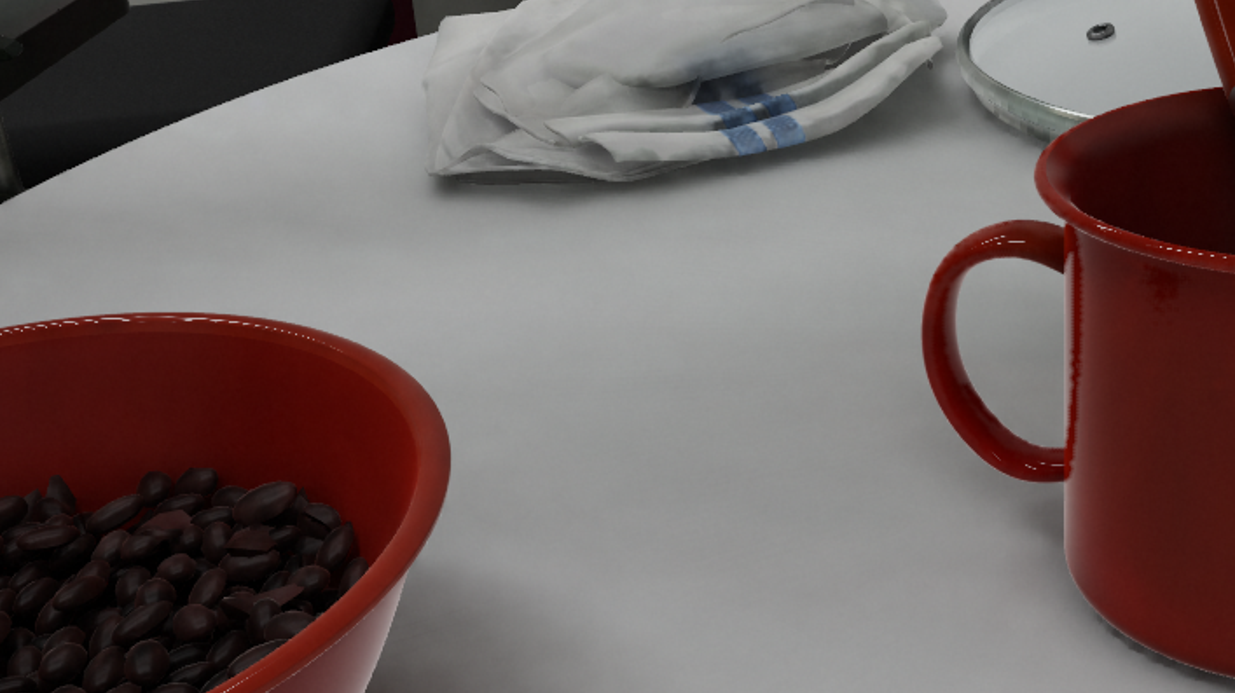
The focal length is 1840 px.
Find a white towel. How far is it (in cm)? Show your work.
Position in the image: (790, 70)
Edges: (428, 117), (941, 3)
Size in the image = sqrt((941 - 428)^2 + (117 - 3)^2) = 526 px
True size ≈ 19.2 cm
Distance = focal length * true size / size in the image = 1840 * 19.2 / 526 = 67.2 cm
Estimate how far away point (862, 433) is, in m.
0.415
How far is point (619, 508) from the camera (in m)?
0.396
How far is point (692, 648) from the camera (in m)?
0.346
